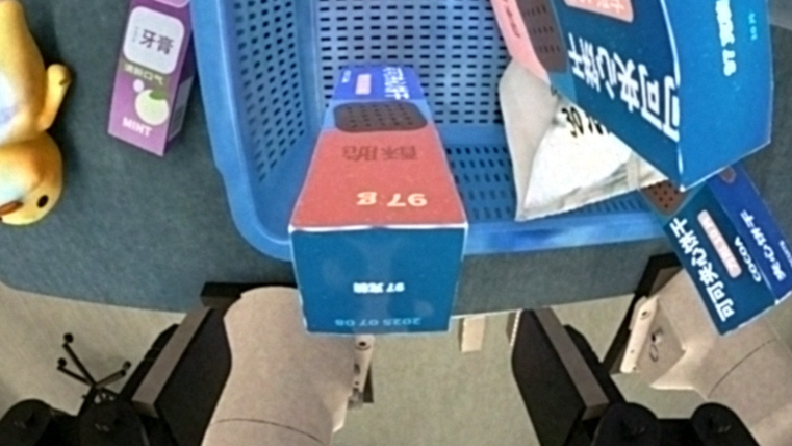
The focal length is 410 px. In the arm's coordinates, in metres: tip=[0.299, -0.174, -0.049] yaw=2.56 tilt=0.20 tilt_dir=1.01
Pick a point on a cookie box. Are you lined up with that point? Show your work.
Cookie box: at (357, 189)
Spot straight below the gripper: (371, 270)
Gap right in the picture ≈ -0.005 m
Gap up in the picture ≈ 0.016 m
Picture right, in the arm's axes = (cos(yaw), sin(yaw)) = (cos(2.56), sin(2.56)) = (-0.836, 0.549)
Picture up, in the arm's axes = (-sin(yaw), cos(yaw)) = (-0.549, -0.836)
Move = gap right × picture right + gap up × picture up = -0.005 × (-0.836, 0.549) + 0.016 × (-0.549, -0.836) = (-0.005, -0.016) m
Goal = tip + move = (0.299, -0.174) + (-0.005, -0.016) = (0.294, -0.190) m
Length of the move = √((-0.005)² + (-0.016)²) = 0.017 m
Lined up (within 0.02 m)? 0.017 < 0.02, so yes
